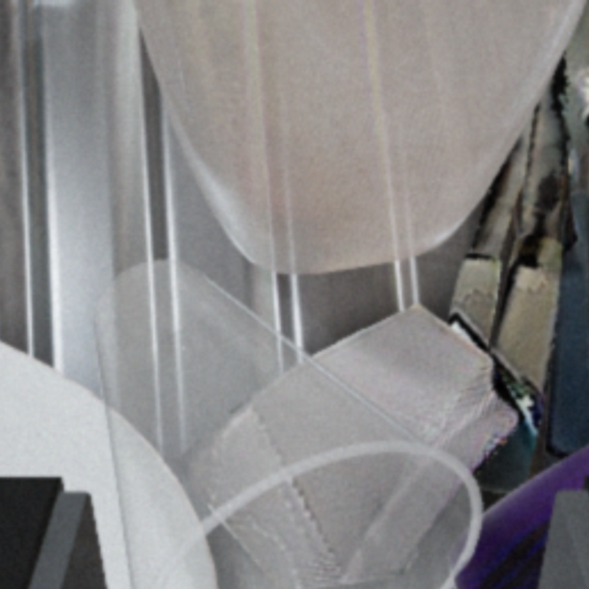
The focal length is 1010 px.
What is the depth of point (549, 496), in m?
0.22
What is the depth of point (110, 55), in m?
0.29
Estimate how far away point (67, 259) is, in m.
0.28
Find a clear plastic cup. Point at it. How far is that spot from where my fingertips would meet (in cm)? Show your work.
Where the fingertips would meet: pixel (322, 581), depth: about 10.9 cm
Clear plastic cup: pixel (195, 386), depth: about 20.2 cm
Ahead = object depth - fingertip depth = 20.2 - 10.9 = 9.3 cm
Right of the fingertips: about -2.5 cm
Down from the fingertips: about -2.6 cm
Total distance = sqrt(ahead^2 + right^2 + down^2) = sqrt(9.3^2 + (-2.5)^2 + (-2.6)^2) = 10.0 cm
